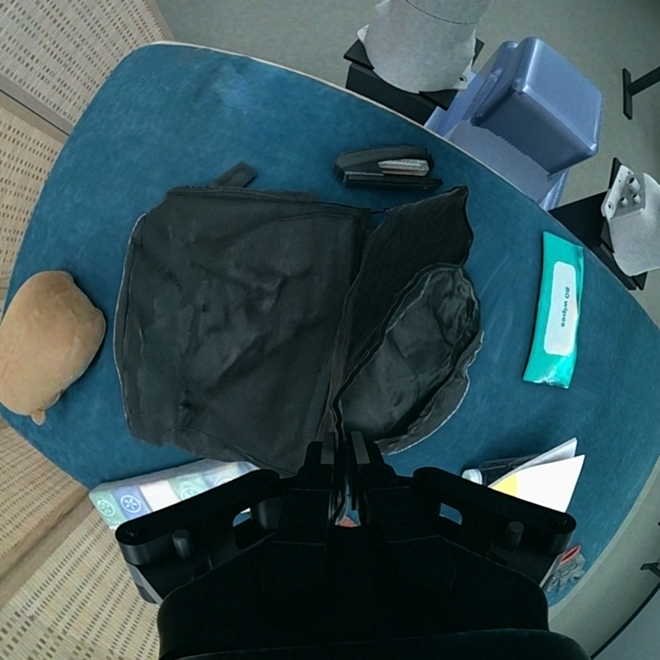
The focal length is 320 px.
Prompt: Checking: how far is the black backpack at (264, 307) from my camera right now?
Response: 30.4 centimetres or so.

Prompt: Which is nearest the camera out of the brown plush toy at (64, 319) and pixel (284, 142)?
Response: The brown plush toy at (64, 319) is nearer.

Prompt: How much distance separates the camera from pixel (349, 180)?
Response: Approximately 34.6 centimetres.

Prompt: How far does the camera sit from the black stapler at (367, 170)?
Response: Maybe 34.7 centimetres.

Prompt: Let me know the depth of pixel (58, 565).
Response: Pixel (58, 565) sits about 34.8 centimetres away.

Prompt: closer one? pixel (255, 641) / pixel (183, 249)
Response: Pixel (255, 641), it seems.

